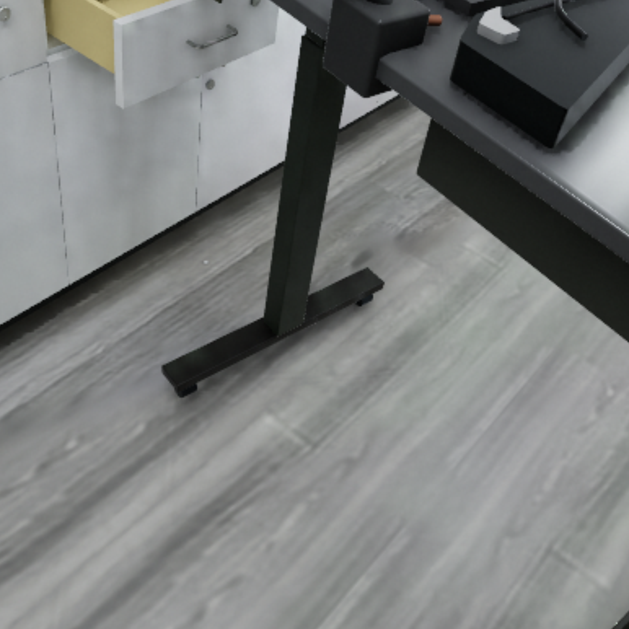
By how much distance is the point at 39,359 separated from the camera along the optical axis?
1.864 metres

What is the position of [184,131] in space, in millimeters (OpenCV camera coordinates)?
(-297, -422, 1909)

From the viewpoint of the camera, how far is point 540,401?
78.11 inches

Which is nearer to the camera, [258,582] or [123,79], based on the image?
[123,79]

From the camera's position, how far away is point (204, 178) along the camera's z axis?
2.074 meters

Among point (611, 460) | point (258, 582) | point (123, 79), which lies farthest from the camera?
point (611, 460)

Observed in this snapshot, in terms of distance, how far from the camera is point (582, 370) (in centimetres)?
207.8

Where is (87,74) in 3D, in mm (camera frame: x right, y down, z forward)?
(-430, -456, 1579)

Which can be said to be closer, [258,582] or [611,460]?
[258,582]

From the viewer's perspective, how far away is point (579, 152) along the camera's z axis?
812 mm

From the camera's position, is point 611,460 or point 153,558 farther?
point 611,460

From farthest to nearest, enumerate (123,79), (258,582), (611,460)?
(611,460) > (258,582) > (123,79)

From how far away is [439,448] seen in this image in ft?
6.047

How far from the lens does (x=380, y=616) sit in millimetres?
1552

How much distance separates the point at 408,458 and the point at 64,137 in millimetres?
977

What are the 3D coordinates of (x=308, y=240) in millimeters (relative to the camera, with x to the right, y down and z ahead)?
(-11, -156, 1731)

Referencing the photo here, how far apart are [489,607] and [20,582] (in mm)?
876

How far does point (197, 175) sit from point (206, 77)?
0.267 m

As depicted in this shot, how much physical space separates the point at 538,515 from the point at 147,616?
2.718ft

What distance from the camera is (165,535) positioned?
160.9 cm

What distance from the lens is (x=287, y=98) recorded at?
2176 millimetres

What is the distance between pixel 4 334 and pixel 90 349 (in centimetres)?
19.5

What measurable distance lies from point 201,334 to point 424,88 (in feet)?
4.006
